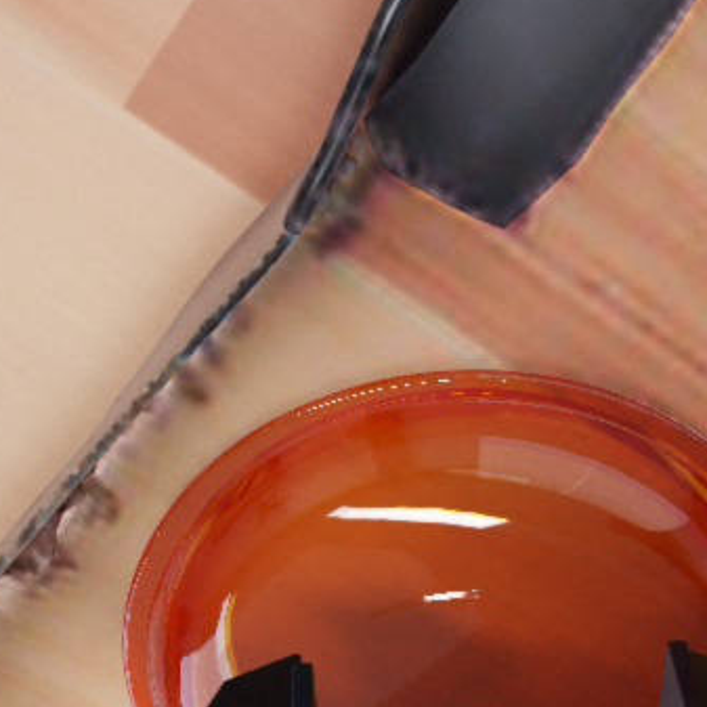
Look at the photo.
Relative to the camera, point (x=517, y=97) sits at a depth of 116 millimeters.
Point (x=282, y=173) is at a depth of 121 millimeters.
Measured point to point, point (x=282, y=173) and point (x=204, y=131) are 9 millimeters apart.
